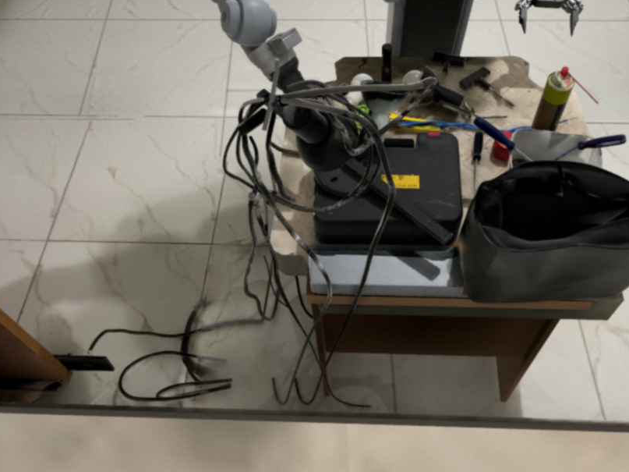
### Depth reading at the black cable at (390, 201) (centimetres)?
96.1 cm

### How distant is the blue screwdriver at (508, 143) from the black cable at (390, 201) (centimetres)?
40.6 cm

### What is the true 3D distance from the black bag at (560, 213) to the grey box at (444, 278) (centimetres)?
24.9 cm

